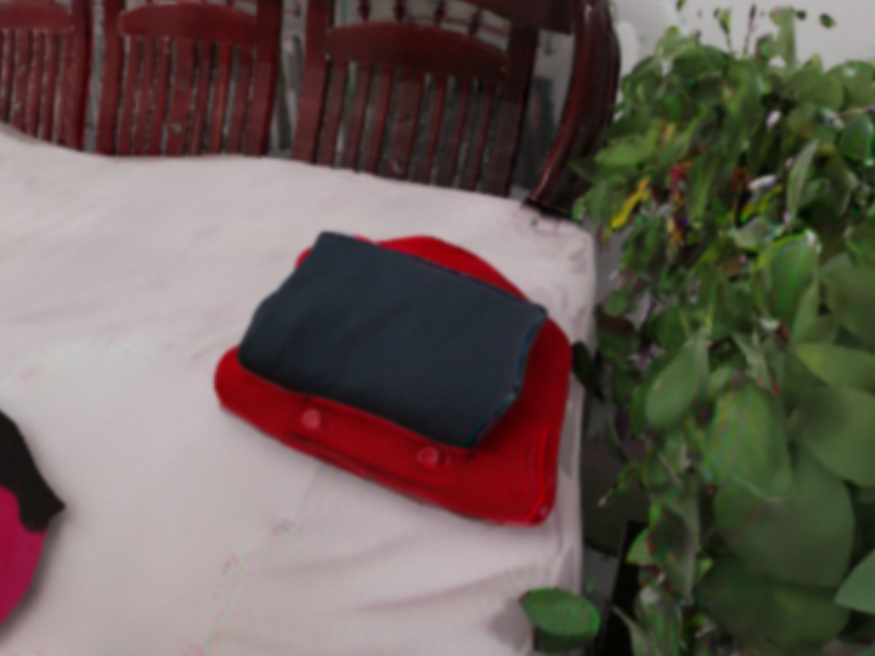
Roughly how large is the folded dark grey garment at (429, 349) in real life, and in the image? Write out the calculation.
True size ≈ 29.0 cm
Endpoints: (268, 294), (522, 382)
Size in the image = √((522 − 268)² + (382 − 294)²) = 269 px
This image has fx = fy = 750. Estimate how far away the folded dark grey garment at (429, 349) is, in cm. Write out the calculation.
Depth = focal length × true size / size in the image = 750 × 29.0 / 269 = 80.9 cm
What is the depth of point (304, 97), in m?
1.33
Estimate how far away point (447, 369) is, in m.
0.74
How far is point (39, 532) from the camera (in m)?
0.71
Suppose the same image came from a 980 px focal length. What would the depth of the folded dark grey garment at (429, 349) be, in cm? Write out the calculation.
Depth = focal length × true size / size in the image = 980 × 29.0 / 269 = 105.7 cm
